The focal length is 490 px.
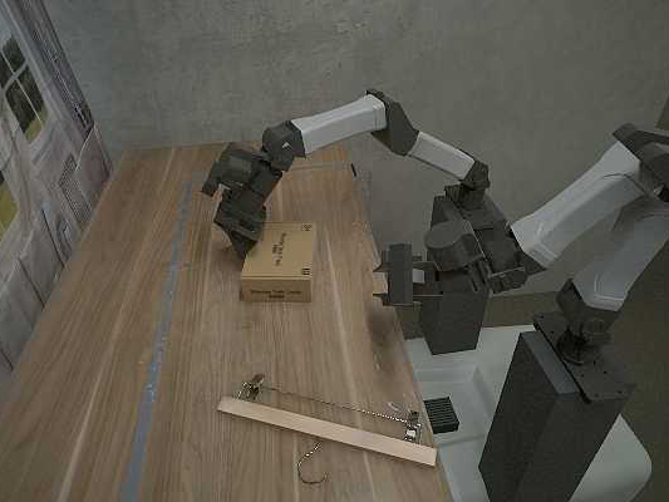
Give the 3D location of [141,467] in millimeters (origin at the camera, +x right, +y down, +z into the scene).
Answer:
(-294, 329, 732)

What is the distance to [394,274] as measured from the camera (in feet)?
2.417

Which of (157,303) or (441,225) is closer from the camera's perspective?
(441,225)

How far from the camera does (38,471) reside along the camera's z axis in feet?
2.385

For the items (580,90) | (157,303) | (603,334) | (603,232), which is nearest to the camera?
(603,334)

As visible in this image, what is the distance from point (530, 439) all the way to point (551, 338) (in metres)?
0.205

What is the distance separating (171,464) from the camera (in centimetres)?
73.5

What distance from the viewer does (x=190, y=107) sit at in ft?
5.090

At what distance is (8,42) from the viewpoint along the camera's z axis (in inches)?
41.54

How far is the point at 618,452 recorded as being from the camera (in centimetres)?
126.9

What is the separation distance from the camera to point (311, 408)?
2.664 ft

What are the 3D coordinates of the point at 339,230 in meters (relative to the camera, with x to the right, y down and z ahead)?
(0.011, -0.051, 1.214)

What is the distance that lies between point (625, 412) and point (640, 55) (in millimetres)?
1215

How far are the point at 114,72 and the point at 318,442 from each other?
49.86 inches

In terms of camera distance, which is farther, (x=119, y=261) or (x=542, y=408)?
(x=119, y=261)

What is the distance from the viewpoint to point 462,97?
64.93 inches

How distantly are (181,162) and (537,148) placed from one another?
1.253 m
